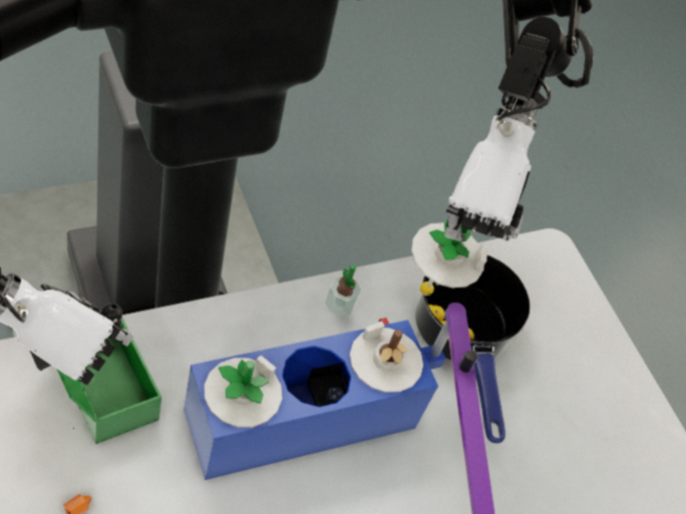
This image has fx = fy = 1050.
The distance from the camera to pixel [259, 128] is 1.6 m.
Judging by eye, the blue box at [302, 419] is 1.4 m from the camera.
Between pixel [383, 80] and the green plant at [253, 402], the one closer to the camera is the green plant at [253, 402].
Between pixel [211, 487] and pixel [558, 233], the one closer to the camera is pixel [211, 487].
Pixel [374, 254] lies at a distance from the green plant at [253, 402] of about 1.3 m.
In camera coordinates, pixel [374, 254] has a depth of 2.7 m.
Between pixel [132, 152] and pixel [522, 459], the greater distance from the camera belongs to pixel [132, 152].
